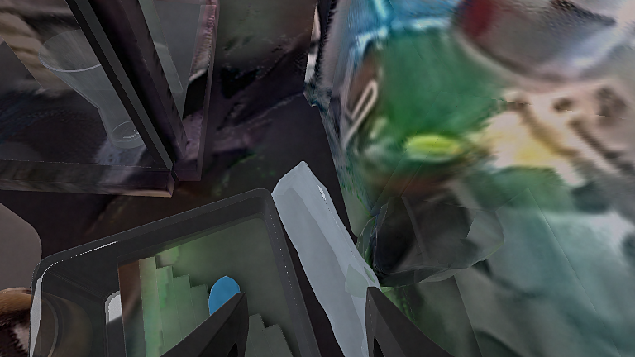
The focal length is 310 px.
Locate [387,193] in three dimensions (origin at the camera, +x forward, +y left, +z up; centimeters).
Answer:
(18.2, -4.1, -0.9)

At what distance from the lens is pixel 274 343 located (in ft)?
0.57

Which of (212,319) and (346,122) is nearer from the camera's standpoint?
(212,319)

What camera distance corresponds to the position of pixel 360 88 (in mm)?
193

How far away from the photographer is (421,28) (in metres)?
0.14

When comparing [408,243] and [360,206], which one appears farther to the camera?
[360,206]

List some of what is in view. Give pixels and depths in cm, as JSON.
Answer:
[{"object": "translucent box", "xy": [69, 297], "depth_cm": 17.7}]

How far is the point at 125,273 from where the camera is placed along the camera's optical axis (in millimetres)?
192

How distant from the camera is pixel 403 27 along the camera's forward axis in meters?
0.14

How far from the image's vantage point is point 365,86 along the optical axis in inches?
7.23

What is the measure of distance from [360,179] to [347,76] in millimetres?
72

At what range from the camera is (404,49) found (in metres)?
0.14

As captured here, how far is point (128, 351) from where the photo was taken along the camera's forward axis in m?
0.17

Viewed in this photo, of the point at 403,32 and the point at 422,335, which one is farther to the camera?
the point at 403,32

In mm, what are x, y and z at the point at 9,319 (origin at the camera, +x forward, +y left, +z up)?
(192, 191, -87)

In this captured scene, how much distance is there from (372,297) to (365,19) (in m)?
0.15

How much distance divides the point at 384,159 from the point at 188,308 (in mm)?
142

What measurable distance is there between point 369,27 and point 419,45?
4.6cm
